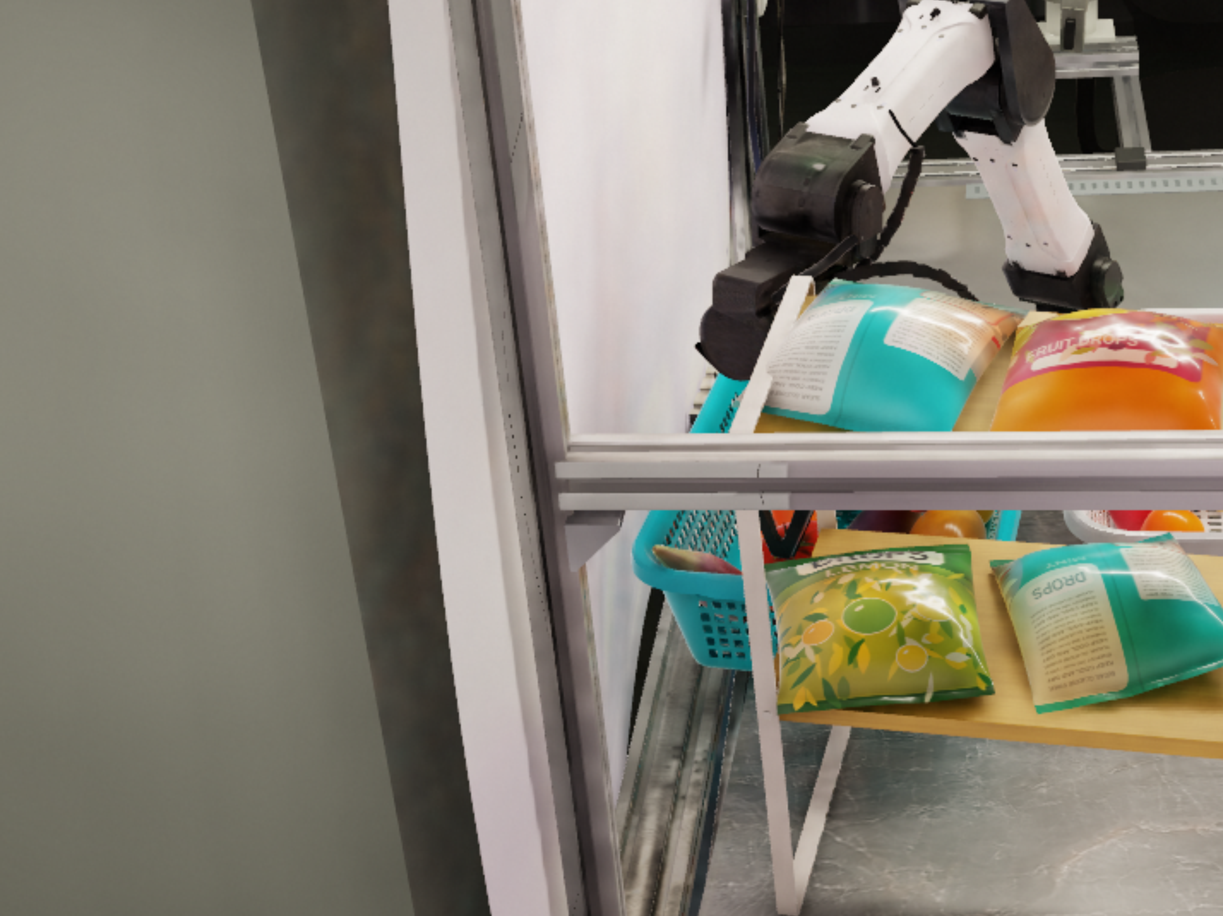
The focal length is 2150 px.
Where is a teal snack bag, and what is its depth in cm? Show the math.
Pixel: (1127, 594)
Edges: (1017, 641), (1207, 582)
Size in pixels = sqrt((1207 - 1017)^2 + (641 - 582)^2) = 199 px
Actual size ≈ 12.0 cm
Distance = focal length * actual size / size in pixels = 2150 * 12.0 / 199 = 129.6 cm
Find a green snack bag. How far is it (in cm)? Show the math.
Pixel: (824, 622)
Edges: (778, 636), (977, 619)
Size in pixels = sqrt((977 - 778)^2 + (636 - 619)^2) = 200 px
Actual size ≈ 12.1 cm
Distance = focal length * actual size / size in pixels = 2150 * 12.1 / 200 = 130.1 cm
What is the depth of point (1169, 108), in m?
3.207
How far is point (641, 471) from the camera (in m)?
1.096
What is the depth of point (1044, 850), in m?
1.389
